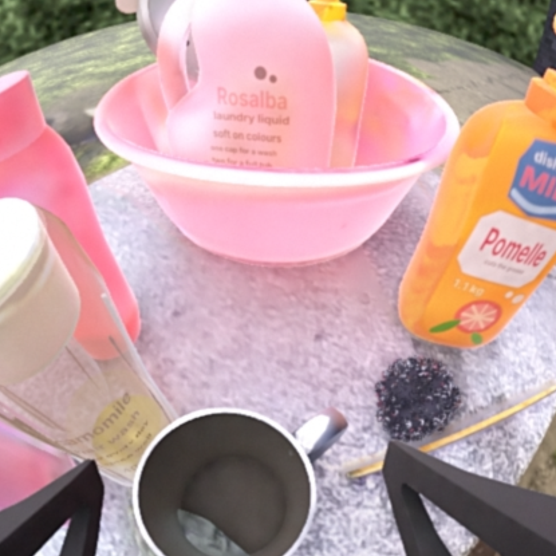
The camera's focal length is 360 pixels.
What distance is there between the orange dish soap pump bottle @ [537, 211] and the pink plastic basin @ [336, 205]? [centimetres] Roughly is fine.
14 centimetres
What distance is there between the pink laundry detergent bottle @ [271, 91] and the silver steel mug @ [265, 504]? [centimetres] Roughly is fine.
31 centimetres
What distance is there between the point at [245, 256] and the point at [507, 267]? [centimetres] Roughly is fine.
21 centimetres
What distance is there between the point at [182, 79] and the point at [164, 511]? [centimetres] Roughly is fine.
35 centimetres
